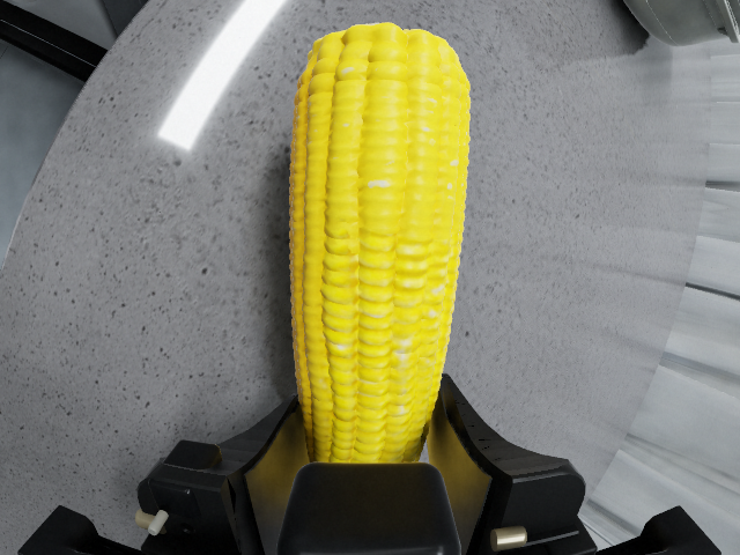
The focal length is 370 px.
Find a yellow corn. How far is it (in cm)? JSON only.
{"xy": [402, 220], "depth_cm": 8.1}
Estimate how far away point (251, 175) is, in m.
0.138
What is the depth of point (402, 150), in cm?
7.6
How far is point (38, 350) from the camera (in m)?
0.107
